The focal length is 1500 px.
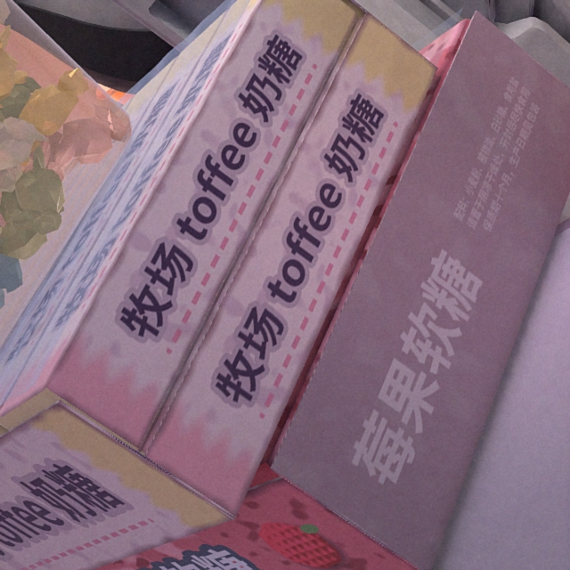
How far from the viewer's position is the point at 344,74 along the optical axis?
0.309 m

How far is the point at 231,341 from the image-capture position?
0.903 ft

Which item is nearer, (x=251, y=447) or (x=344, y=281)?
(x=251, y=447)

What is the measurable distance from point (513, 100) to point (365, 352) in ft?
0.251

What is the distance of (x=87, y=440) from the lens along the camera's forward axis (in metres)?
0.262

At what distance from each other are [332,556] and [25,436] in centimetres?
6.5

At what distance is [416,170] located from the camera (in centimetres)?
31.0

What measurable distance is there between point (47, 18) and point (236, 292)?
1.060ft

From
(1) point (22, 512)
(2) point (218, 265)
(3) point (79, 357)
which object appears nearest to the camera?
(3) point (79, 357)

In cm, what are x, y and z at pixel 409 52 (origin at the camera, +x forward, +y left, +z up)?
(32.1, -2.6, 4.9)

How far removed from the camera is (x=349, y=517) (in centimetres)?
27.6

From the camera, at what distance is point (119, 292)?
0.877 feet

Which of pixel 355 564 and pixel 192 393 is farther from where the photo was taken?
pixel 355 564

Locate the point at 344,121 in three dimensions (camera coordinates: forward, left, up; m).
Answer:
(0.305, -0.012, 0.033)

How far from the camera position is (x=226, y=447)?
268 mm

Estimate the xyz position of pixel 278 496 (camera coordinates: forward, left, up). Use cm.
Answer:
(27.9, 0.1, -3.9)

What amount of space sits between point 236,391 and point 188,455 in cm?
1.6

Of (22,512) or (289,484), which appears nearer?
(289,484)

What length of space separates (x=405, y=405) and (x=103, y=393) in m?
0.063

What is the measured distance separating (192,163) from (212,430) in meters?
0.052

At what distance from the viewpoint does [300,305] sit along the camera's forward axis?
286mm

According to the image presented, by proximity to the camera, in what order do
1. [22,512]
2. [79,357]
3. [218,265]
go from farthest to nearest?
[22,512]
[218,265]
[79,357]

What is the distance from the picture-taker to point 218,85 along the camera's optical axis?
0.293 m
